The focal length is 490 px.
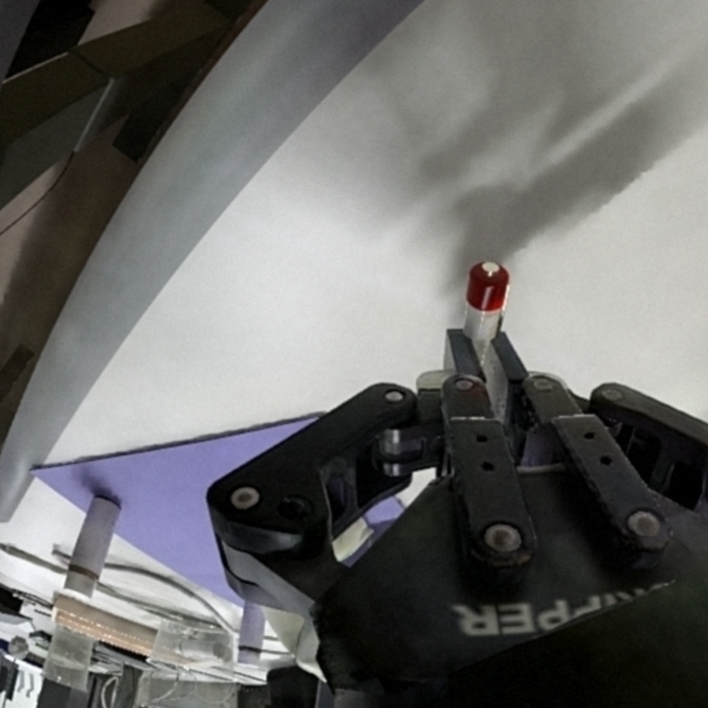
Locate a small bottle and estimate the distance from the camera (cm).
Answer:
[101, 506], 31.3 cm

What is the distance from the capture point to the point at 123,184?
36.09 inches

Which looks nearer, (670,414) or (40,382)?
(670,414)

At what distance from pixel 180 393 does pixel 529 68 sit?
8.17 inches

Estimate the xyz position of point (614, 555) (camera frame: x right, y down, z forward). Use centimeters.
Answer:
(4.3, 3.5, 7.0)

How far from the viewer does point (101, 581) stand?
1.690 feet

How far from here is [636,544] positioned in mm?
67

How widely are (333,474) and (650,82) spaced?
0.15 meters

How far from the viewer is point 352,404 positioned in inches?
4.56

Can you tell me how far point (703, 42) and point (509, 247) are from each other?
0.335 feet

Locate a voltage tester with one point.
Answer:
(489,299)

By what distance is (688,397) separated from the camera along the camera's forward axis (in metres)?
0.23

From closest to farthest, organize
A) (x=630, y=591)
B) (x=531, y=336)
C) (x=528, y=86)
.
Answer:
(x=630, y=591), (x=528, y=86), (x=531, y=336)

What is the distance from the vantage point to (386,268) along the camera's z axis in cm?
17.8

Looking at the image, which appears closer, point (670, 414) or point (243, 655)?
point (670, 414)

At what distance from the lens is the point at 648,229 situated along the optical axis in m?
0.16

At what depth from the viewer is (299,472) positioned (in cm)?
9.3

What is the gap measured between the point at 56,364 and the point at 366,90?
0.712 ft

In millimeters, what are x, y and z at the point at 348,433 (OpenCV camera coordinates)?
(-1, 17, 105)
